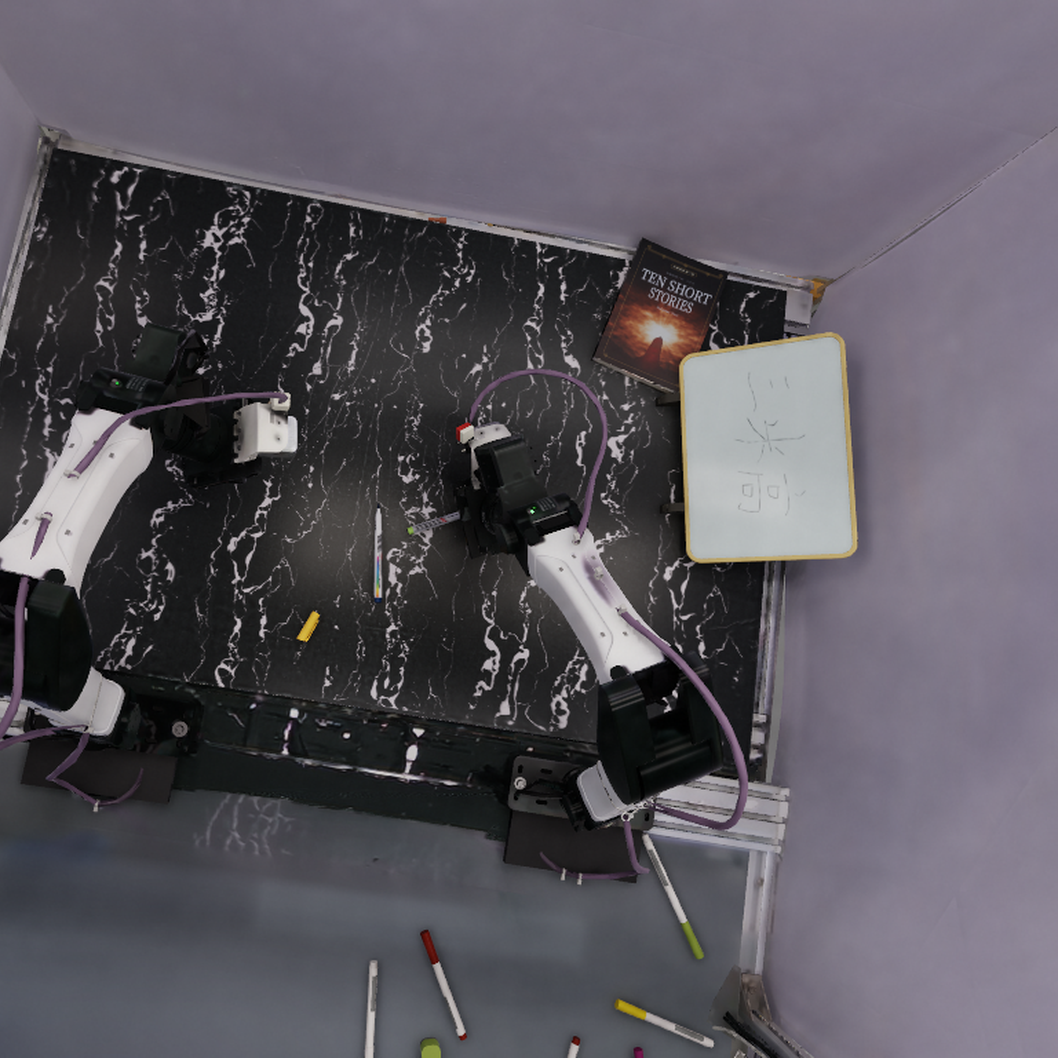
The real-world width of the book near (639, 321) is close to 14.0 cm.
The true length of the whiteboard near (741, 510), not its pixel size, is 30.1 cm.
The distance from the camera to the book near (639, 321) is 113.5 cm.
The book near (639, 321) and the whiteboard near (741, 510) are 31.2 cm apart.
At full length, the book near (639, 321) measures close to 20.9 cm.
